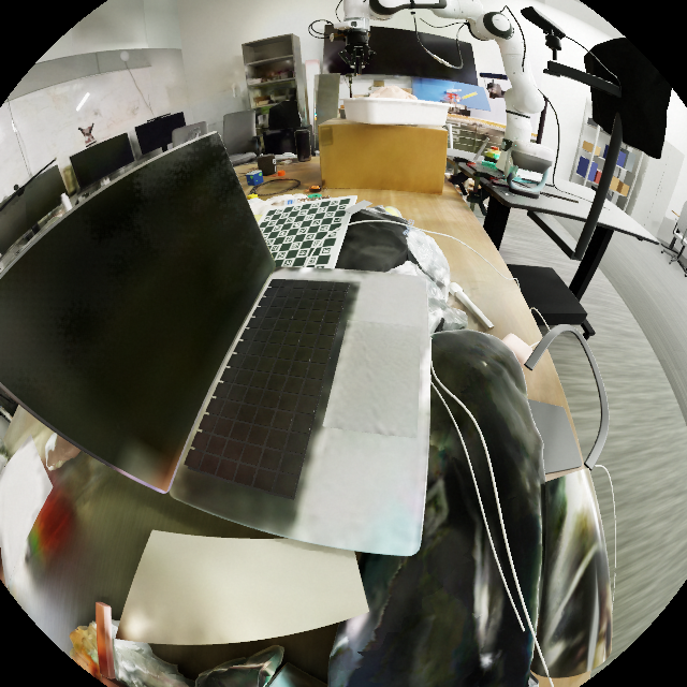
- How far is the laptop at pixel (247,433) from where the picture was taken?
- about 24.9 centimetres
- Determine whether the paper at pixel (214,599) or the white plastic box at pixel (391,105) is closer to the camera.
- the paper
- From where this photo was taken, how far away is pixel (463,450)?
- about 26.3 centimetres
